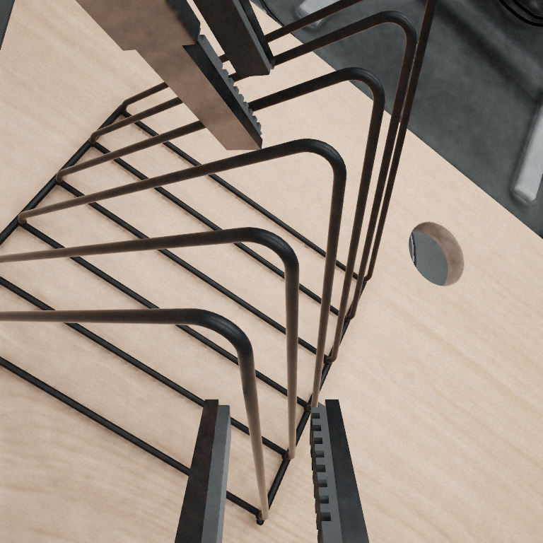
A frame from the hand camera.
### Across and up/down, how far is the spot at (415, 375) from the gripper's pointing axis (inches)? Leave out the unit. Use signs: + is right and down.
+3.7, +4.9

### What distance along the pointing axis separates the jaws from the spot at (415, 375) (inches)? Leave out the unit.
6.3

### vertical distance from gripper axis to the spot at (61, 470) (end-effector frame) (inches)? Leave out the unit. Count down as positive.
+3.8

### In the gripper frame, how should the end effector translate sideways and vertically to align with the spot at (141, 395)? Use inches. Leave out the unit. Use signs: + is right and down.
-2.6, +3.3

